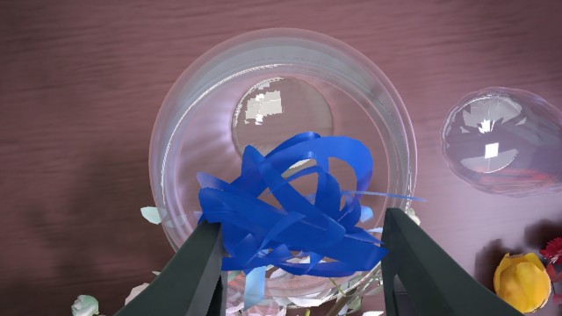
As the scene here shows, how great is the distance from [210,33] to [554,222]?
27.3 centimetres

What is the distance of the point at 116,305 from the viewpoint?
38.2cm

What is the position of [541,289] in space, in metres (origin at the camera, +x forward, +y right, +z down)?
(0.349, 0.172, 0.087)

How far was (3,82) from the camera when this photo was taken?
14.05 inches

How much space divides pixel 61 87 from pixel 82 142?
3.9cm

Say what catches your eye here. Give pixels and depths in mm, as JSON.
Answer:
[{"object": "small clear container", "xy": [488, 147], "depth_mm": 293}, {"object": "yellow tulip", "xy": [515, 282], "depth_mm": 350}, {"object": "red flower", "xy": [554, 249], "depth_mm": 360}]

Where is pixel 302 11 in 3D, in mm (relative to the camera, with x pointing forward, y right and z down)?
(349, 14, -97)

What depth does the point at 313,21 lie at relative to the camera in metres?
0.350

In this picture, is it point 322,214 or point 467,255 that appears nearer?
point 322,214

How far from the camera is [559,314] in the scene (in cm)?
38.3

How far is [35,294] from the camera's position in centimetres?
38.1

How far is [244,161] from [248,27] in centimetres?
26.4

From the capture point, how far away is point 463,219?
0.371m

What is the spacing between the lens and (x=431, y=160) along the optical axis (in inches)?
14.36

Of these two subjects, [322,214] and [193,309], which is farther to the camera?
[322,214]

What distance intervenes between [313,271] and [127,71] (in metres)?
0.271

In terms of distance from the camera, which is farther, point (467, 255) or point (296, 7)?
point (467, 255)

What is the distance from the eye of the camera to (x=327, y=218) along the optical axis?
10.4 cm
